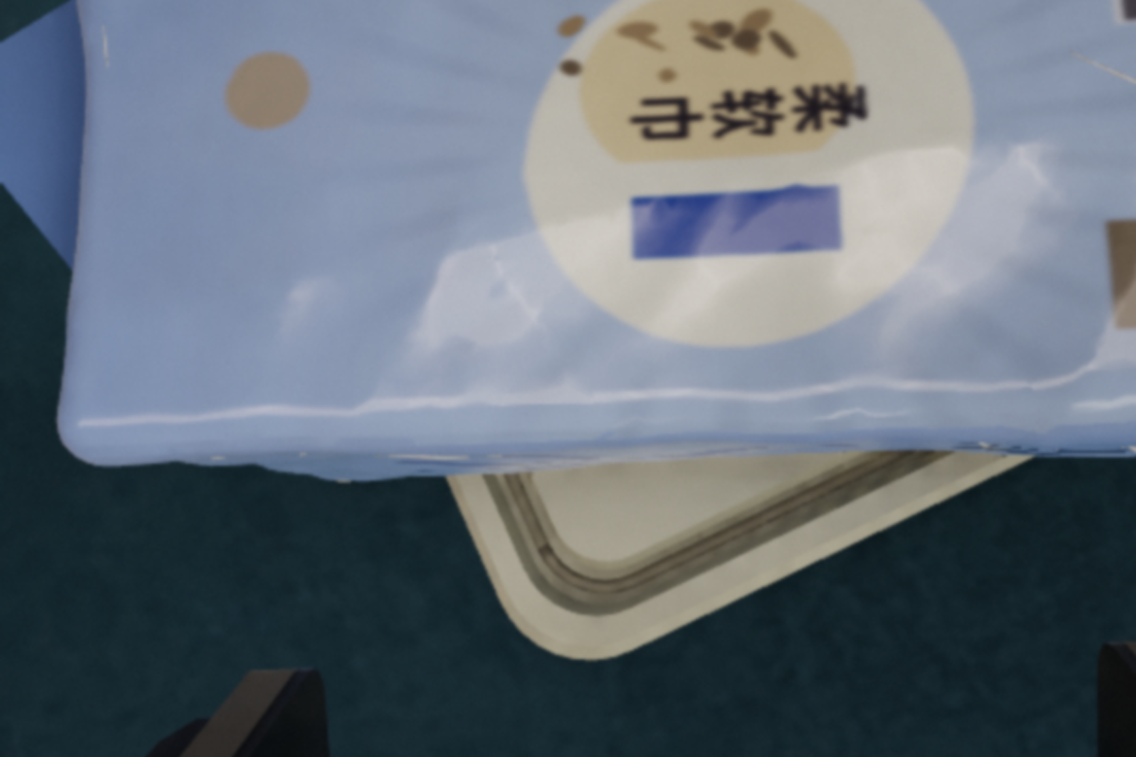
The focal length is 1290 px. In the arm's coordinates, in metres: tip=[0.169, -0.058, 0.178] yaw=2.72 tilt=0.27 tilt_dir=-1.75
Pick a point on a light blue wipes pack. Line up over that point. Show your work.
Light blue wipes pack: pixel (749, 194)
Spot straight below the gripper: (750, 586)
Offset right in the picture ≈ 0.007 m
Offset up in the picture ≈ 0.068 m
Picture right, in the arm's axes = (cos(yaw), sin(yaw)) = (cos(2.72), sin(2.72)) = (-0.912, 0.409)
Picture up, in the arm's axes = (-sin(yaw), cos(yaw)) = (-0.409, -0.912)
Move = offset right × picture right + offset up × picture up = 0.007 × (-0.912, 0.409) + 0.068 × (-0.409, -0.912) = (-0.034, -0.059) m
Goal = tip + move = (0.169, -0.058) + (-0.034, -0.059) = (0.135, -0.117) m
Distance to move = √((-0.034)² + (-0.059)²) = 0.068 m
Already lined up (within 0.02 m)? 0.068 ≥ 0.02, so no
